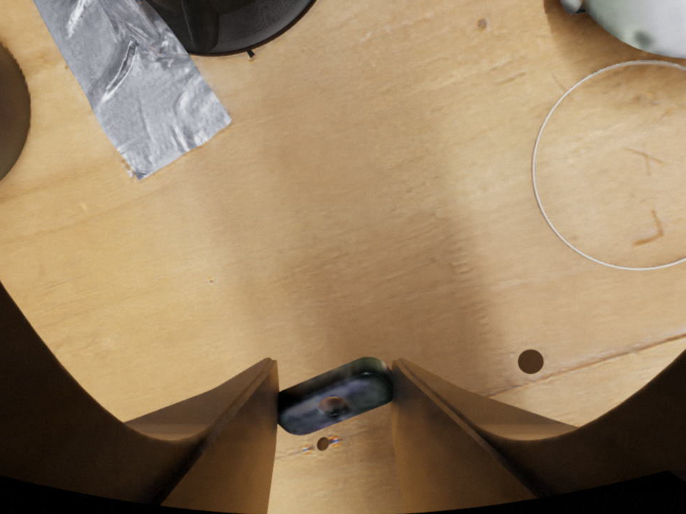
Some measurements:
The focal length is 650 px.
Current distance from fingertips to the light elastic? (in millimetres) 188 millimeters
